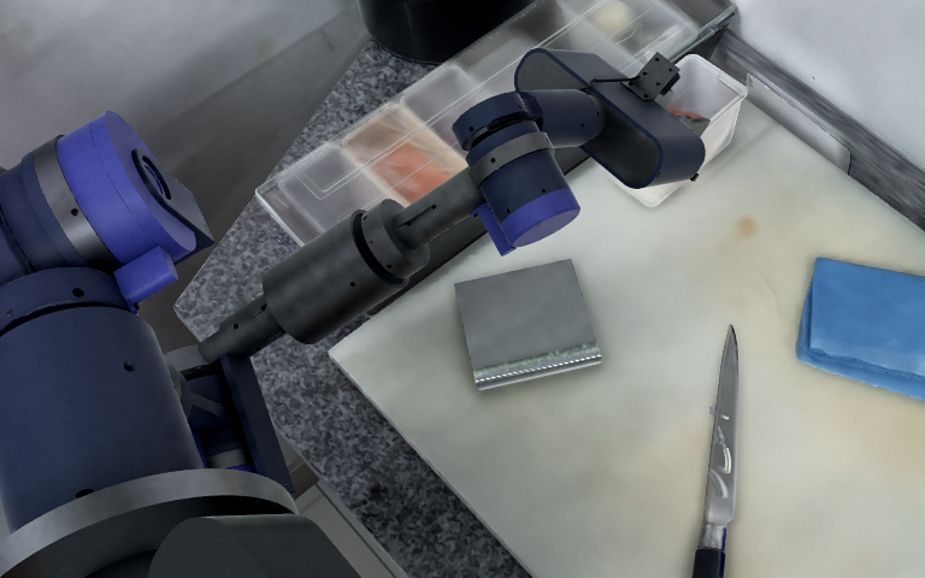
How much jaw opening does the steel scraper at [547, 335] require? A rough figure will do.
0.1 m

